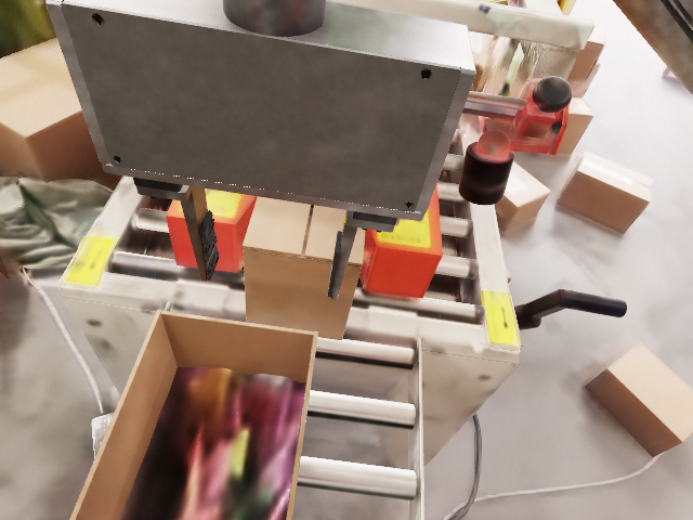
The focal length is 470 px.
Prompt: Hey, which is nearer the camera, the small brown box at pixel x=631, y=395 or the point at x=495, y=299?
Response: The point at x=495, y=299 is nearer the lens.

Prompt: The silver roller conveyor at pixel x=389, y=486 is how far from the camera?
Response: Estimated at 43.2 cm.

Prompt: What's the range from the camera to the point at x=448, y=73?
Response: Close to 18.2 cm.

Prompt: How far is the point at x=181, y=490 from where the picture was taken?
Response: The camera is 30.4 cm from the point at x=181, y=490.

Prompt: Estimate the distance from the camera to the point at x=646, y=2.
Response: The point at x=646, y=2 sits about 16.8 cm away.

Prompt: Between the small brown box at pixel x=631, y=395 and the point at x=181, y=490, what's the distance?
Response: Around 107.8 cm, point to point.

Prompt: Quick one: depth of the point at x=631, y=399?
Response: 106.4 cm from the camera.

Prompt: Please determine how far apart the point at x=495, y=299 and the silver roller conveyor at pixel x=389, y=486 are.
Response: Straight line: 26.6 cm.

